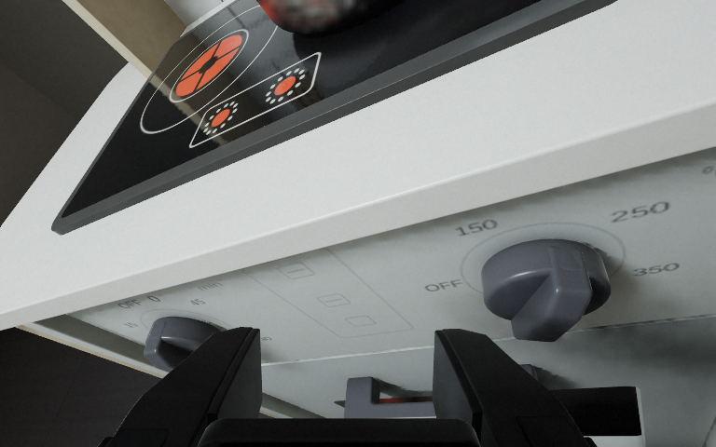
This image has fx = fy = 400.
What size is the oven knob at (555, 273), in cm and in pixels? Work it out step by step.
True size ≈ 3.9 cm
Edges: (499, 316), (591, 247)
Size in pixels = √((591 − 499)² + (316 − 247)²) = 115 px
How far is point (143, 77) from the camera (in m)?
0.329
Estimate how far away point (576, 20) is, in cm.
10.3
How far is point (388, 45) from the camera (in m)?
0.138
